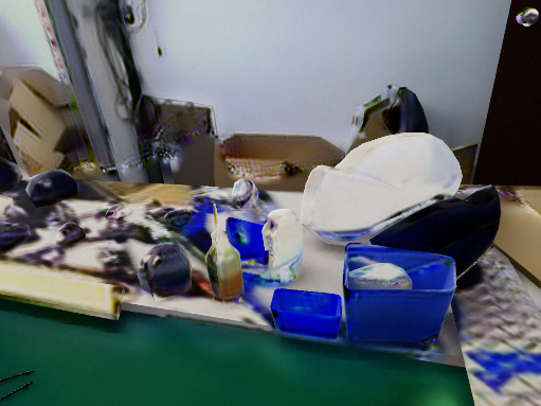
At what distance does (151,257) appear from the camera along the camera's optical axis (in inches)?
27.09

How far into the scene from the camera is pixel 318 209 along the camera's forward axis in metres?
0.735

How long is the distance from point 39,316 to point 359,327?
0.561m

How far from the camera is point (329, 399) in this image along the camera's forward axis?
527 millimetres

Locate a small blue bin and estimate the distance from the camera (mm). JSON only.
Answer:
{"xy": [290, 313], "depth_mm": 583}

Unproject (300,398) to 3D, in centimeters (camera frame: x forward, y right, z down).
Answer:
(53.1, 4.0, 26.2)

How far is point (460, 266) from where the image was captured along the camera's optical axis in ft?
2.110

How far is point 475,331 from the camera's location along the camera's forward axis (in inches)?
21.43

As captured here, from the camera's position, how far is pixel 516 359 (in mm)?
500

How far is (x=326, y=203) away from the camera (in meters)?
0.716

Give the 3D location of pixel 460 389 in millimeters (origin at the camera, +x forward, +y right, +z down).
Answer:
(530, 248, 246)

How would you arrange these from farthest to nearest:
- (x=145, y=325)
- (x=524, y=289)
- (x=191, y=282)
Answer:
1. (x=191, y=282)
2. (x=145, y=325)
3. (x=524, y=289)

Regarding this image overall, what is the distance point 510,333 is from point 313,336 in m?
0.258

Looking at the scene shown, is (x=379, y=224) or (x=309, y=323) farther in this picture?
(x=379, y=224)

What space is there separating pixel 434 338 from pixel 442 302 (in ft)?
0.235

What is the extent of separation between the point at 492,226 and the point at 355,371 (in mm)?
286

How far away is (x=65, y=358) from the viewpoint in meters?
0.615

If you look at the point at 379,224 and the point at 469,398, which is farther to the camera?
the point at 379,224

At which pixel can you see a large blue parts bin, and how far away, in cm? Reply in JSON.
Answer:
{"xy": [378, 310], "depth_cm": 54.8}
